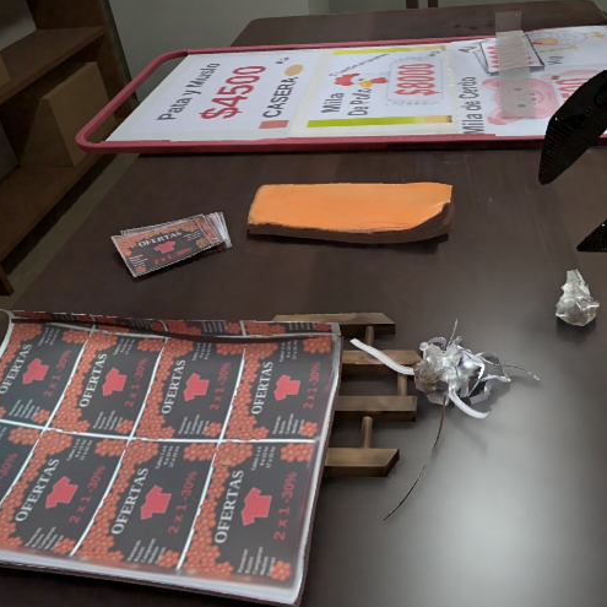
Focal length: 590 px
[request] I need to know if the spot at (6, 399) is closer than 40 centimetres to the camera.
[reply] no
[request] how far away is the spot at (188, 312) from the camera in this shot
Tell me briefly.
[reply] 58.8 centimetres or so.
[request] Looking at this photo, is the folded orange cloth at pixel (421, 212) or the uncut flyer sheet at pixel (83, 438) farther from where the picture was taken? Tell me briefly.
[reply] The folded orange cloth is farther.
